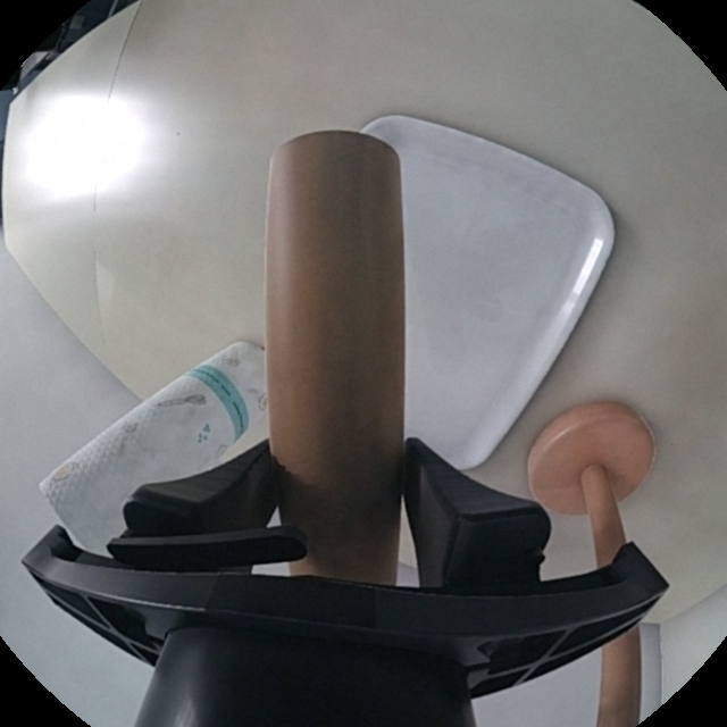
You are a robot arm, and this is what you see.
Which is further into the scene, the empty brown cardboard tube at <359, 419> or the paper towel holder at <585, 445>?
The paper towel holder is the farther one.
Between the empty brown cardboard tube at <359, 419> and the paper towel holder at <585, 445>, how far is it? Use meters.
approx 0.226m
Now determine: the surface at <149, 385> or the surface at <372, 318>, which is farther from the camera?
The surface at <149, 385> is the more distant one.
